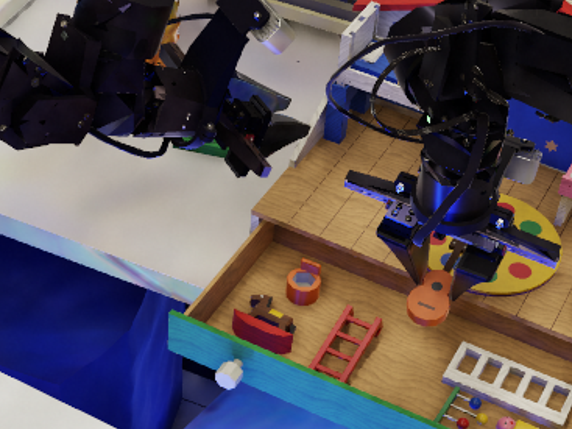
In this image, which is closer: the guitar near column 437, row 286 or the surface at column 74, row 191? Tell me briefly. Answer: the guitar near column 437, row 286
Give the depth of the crib rail near column 533, row 409 relative to the camera. Tell me briefly. Answer: It's 100.4 centimeters away.
So is the surface at column 312, row 333 further from the camera than 150 centimeters, would you say? Yes or no? Answer: No.
How distant is the surface at column 368, row 241 from the guitar near column 437, row 286? Tell me briefly. Answer: Close to 10.0 centimeters.
Can you measure the surface at column 318, row 27 to the crib rail near column 533, row 409? Tell me briefly. Answer: 56.2 centimeters
Please compute the straight-line distance between the surface at column 63, row 262 and the surface at column 275, row 108. Tell me briefly. Answer: approx 57.9 centimeters
Estimate the distance between the camera and the surface at column 318, row 27. Tell me briefly. Answer: Roughly 140.7 centimeters.
Can you tell how far the surface at column 275, row 108 is from the camera? Tell me briefly. Answer: Estimated at 106.0 centimeters.
